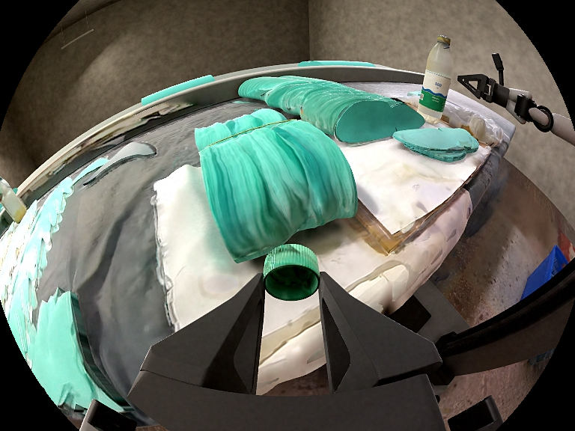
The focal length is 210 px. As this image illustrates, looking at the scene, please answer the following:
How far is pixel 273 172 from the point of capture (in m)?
0.158

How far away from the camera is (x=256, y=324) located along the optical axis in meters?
0.091

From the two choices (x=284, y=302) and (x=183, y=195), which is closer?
(x=284, y=302)

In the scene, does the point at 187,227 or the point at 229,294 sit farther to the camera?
the point at 187,227

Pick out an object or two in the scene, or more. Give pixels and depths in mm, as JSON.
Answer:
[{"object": "brown cardboard sheet", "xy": [380, 237], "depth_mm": 177}, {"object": "green bottle cap", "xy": [286, 261], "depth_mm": 100}]

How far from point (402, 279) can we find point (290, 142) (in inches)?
6.40

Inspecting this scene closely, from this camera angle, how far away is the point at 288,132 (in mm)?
198

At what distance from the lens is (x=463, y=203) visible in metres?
0.206

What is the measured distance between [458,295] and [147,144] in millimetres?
1446

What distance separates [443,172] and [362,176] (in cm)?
14.0

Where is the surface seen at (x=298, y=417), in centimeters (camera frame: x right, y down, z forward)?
(0.2, 3.9, 2.6)

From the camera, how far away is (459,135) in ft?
0.999

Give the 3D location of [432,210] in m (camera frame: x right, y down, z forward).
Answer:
(0.166, -0.006, 0.196)

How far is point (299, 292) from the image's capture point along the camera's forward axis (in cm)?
11.7

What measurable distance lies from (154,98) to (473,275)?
6.022ft

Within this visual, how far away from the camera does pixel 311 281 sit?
0.118 metres

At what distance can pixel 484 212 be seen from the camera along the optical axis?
1.169 meters

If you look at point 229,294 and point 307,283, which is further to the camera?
point 229,294
